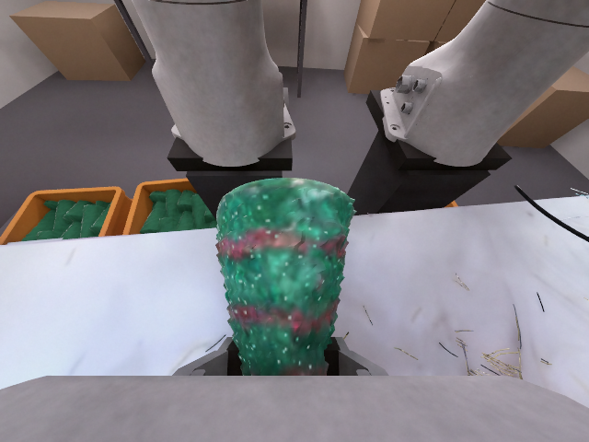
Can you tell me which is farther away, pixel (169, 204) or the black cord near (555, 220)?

The farther one is pixel (169, 204).

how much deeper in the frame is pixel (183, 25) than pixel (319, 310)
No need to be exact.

My estimate is 0.04 meters.

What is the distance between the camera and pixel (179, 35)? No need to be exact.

About 0.14 meters from the camera.

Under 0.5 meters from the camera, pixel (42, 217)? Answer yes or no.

No

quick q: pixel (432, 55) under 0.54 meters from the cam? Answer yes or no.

Yes

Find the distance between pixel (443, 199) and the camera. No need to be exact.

About 0.34 meters from the camera.

